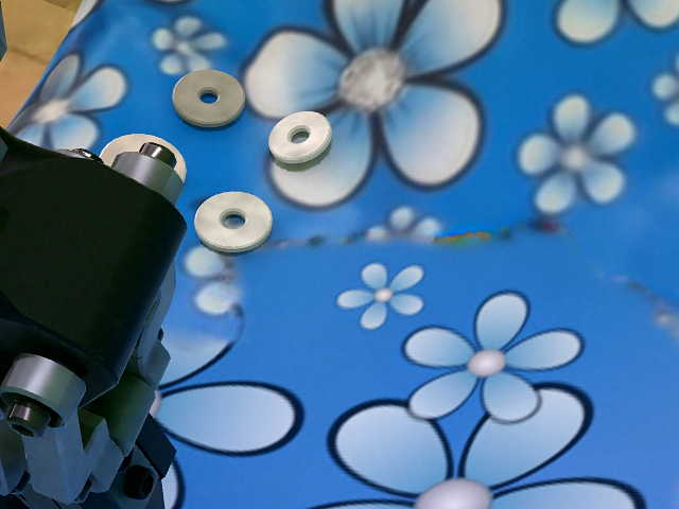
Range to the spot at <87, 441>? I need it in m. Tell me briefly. Maybe 0.356 m.
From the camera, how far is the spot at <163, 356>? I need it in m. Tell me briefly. Roughly 0.376 m.
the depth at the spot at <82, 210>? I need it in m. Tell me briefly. Approximately 0.327 m.
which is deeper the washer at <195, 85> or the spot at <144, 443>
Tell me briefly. Farther: the washer at <195, 85>
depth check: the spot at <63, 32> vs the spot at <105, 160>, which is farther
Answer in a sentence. The spot at <63, 32> is the farther one.
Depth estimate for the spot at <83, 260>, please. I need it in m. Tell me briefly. Estimated at 0.325 m.
